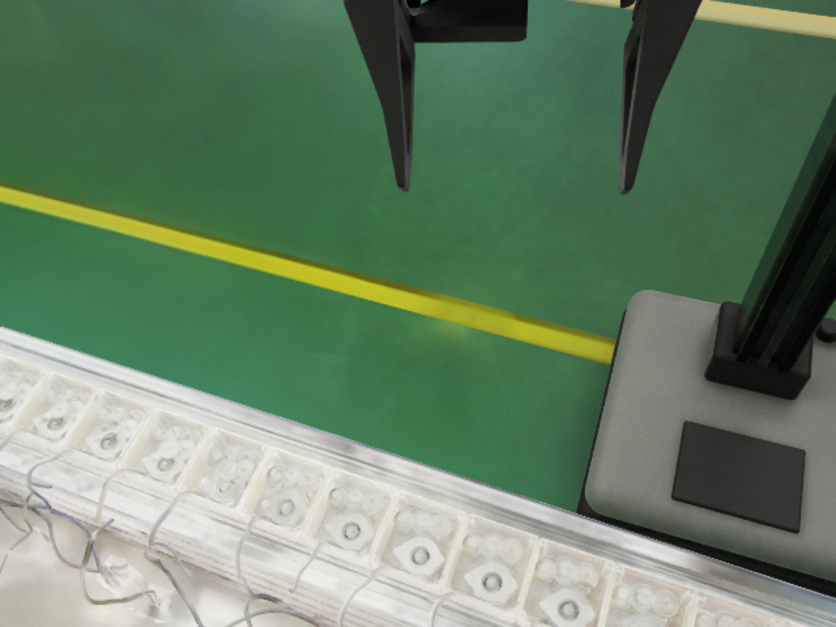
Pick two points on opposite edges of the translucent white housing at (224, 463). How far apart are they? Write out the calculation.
Actual size ≈ 5.6 cm
Edges: (208, 509), (235, 433)
Size in the image = √((235 - 208)² + (509 - 433)²) = 81 px
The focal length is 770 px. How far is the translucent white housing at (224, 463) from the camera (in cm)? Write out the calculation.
Depth = focal length · actual size / size in the image = 770 · 5.6 / 81 = 53.2 cm
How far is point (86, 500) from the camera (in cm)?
57.2
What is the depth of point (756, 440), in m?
1.32
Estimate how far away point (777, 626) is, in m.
0.46
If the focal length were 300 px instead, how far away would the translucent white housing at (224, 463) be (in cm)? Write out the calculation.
Depth = focal length · actual size / size in the image = 300 · 5.6 / 81 = 20.7 cm
